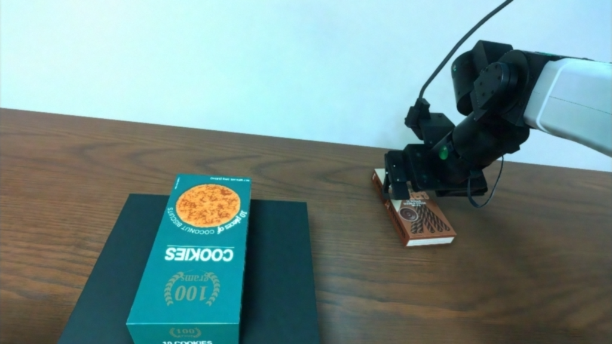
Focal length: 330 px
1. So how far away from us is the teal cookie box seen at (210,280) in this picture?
0.259 meters
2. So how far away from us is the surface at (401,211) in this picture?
0.497 meters
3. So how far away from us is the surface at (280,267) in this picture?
0.326 meters
